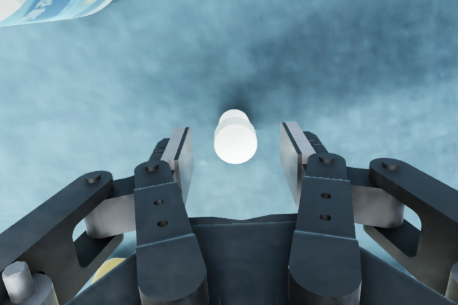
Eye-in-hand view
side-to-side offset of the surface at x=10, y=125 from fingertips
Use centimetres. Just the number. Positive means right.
-12.7

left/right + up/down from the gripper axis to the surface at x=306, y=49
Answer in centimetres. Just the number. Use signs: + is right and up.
3.6, 4.0

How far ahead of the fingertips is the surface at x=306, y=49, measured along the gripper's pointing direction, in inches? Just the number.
1.4

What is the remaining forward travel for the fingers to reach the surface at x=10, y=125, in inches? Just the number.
1.3

